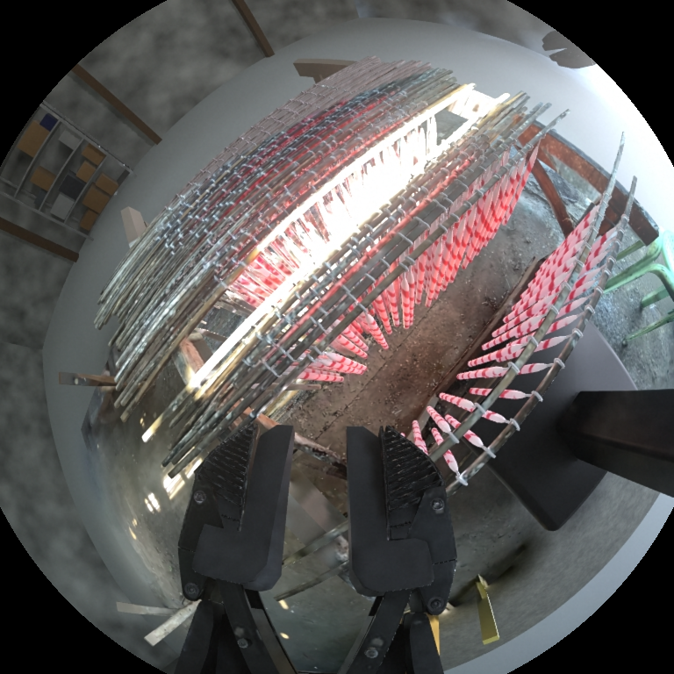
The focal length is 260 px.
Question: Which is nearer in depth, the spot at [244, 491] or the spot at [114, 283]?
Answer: The spot at [244, 491].

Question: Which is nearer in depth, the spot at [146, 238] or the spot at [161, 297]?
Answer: The spot at [161, 297].

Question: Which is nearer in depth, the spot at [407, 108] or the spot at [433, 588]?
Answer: The spot at [433, 588].

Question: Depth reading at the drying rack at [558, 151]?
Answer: 28.0 centimetres.

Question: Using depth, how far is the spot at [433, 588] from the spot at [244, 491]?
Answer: 7.9 centimetres.

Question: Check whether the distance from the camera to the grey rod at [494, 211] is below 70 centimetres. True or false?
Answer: True.

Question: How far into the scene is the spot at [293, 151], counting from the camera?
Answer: 38.4 centimetres.

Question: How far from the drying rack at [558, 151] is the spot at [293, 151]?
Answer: 52.4 centimetres.

